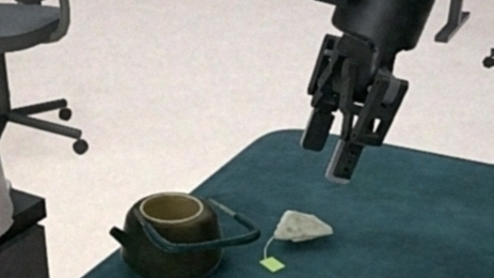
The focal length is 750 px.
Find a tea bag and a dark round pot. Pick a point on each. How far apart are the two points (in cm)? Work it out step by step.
Tea bag: at (292, 220), depth ≈ 70.4 cm
Dark round pot: at (177, 240), depth ≈ 63.2 cm
Difference in the image plane ≈ 11.1 cm
Depth difference = 70.4 - 63.2 = 7.2 cm
Total distance = √(difference in the image plane² + depth difference²) = √(11.1² + 7.2²) = 13.2 cm
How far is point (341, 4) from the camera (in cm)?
57.8
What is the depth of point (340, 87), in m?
0.656
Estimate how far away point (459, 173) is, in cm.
84.1
